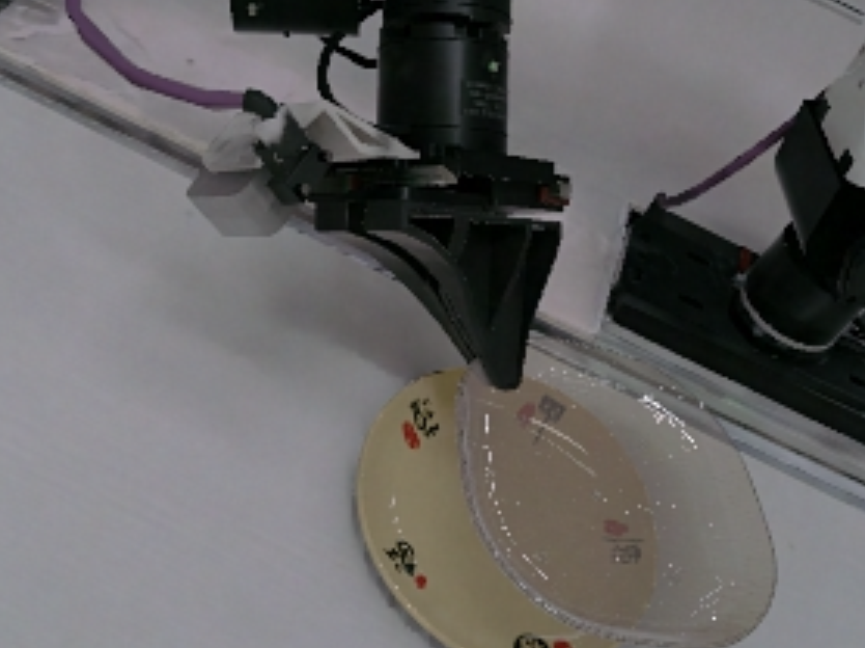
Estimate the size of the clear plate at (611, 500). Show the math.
Real size ≈ 14.5 cm
Edge pixels: (558, 340), (661, 647)
Size in pixels = √((661 − 558)² + (647 − 340)²) = 324 px
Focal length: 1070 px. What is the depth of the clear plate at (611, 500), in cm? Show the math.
Distance = focal length × real size ÷ size in pixels = 1070 × 14.5 ÷ 324 = 47.9 cm
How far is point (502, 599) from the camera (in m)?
0.50
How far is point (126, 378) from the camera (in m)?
0.52
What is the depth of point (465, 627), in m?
0.48
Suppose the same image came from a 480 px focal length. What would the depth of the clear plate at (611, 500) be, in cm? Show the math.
Distance = focal length × real size ÷ size in pixels = 480 × 14.5 ÷ 324 = 21.5 cm
